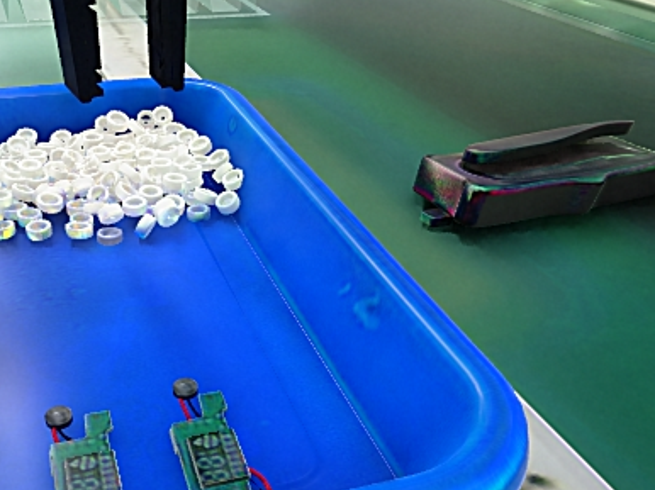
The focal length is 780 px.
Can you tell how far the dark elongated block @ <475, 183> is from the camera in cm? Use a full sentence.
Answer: The dark elongated block @ <475, 183> is at a depth of 28.2 cm.
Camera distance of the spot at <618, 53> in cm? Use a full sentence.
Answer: Along the camera's viewing axis, the spot at <618, 53> is 55.8 cm out.
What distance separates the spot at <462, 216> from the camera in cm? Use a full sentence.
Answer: The spot at <462, 216> sits 28.5 cm from the camera.
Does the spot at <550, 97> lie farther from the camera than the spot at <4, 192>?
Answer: Yes
